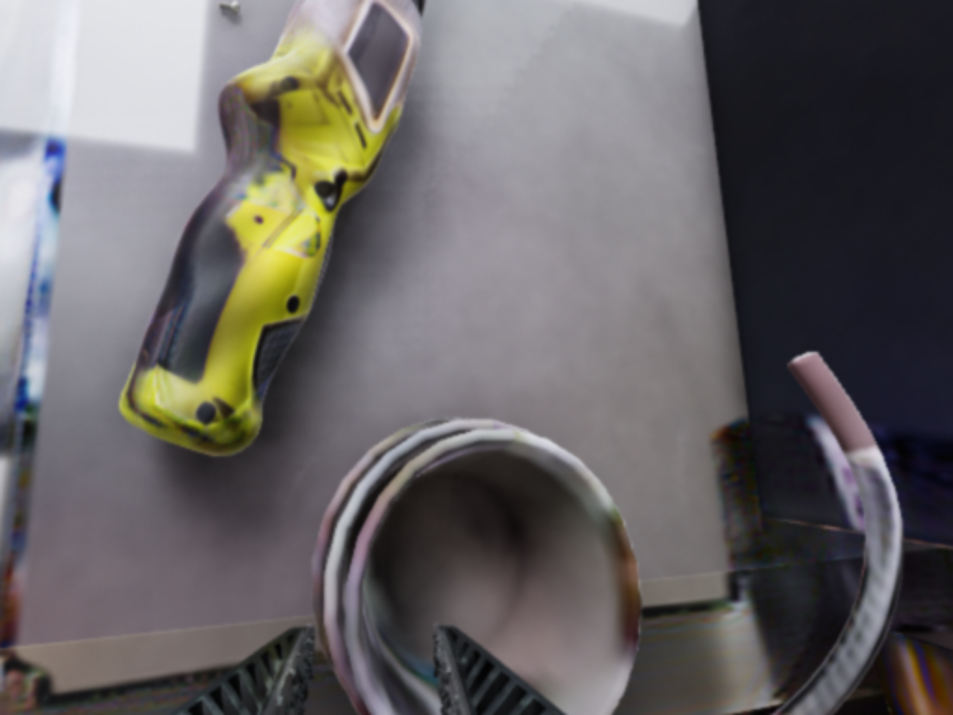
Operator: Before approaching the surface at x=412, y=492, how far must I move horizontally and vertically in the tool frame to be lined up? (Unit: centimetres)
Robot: It's 0.9 cm to the right and 1.6 cm down in the gripper's frame.
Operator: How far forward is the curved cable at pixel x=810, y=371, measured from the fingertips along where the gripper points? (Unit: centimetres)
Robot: That'd be 8.9 cm.
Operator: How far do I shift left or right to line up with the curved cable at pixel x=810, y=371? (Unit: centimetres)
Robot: 15.0 cm to the right, roughly.
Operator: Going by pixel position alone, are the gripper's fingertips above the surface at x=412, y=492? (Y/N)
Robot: N.
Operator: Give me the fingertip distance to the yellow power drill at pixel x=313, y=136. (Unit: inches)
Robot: Something like 5.9 in.
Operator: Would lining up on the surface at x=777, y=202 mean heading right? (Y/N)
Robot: Y.
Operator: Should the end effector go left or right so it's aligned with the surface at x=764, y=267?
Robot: Right.
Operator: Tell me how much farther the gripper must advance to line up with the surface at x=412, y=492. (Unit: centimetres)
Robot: Estimated 7.0 cm.
